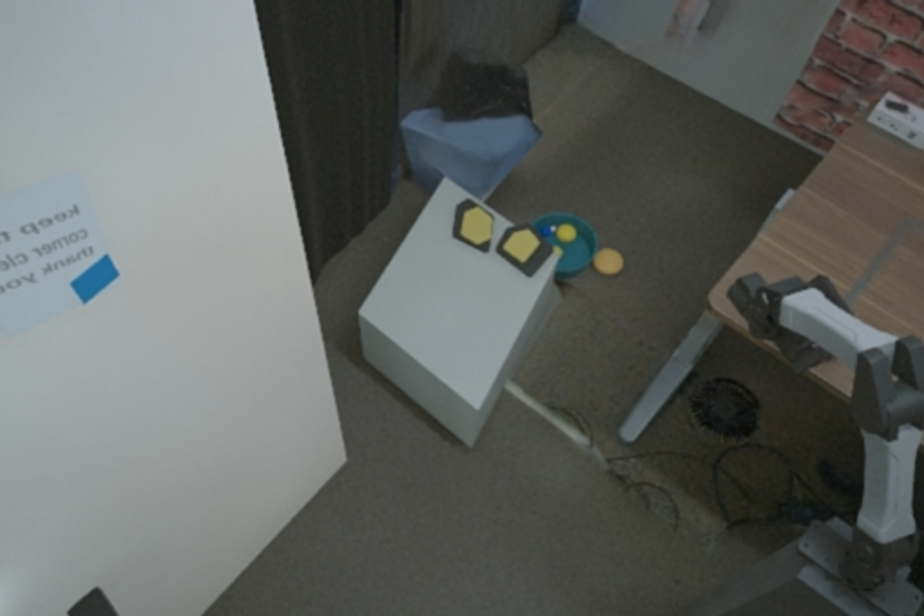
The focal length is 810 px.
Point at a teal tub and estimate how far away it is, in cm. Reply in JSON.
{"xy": [573, 252], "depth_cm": 274.6}
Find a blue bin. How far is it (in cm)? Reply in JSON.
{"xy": [481, 120], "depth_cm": 256.0}
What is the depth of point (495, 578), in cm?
223.6
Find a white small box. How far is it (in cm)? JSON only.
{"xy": [919, 131], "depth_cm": 179.6}
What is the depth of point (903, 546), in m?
1.258
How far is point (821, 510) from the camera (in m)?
2.276
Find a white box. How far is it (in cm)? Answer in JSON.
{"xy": [453, 272], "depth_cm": 237.5}
